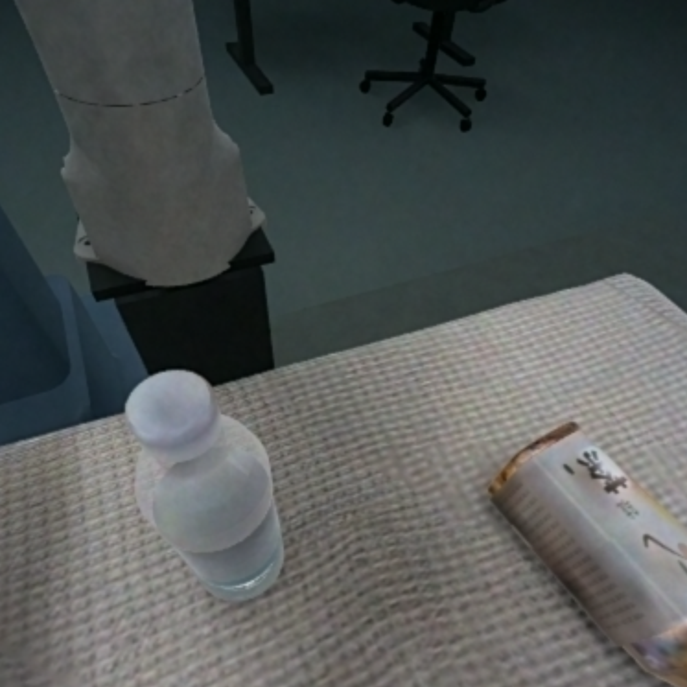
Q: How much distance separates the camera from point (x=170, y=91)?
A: 0.357 m
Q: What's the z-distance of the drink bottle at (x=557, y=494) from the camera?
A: 0.247 m
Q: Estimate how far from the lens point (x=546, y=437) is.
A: 0.271 m
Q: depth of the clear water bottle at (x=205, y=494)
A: 0.160 m
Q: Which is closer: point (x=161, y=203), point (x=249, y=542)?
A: Point (x=249, y=542)
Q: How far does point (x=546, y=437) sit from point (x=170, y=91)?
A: 0.345 m
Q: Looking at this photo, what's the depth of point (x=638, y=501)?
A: 0.244 m
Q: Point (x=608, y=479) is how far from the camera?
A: 0.253 m
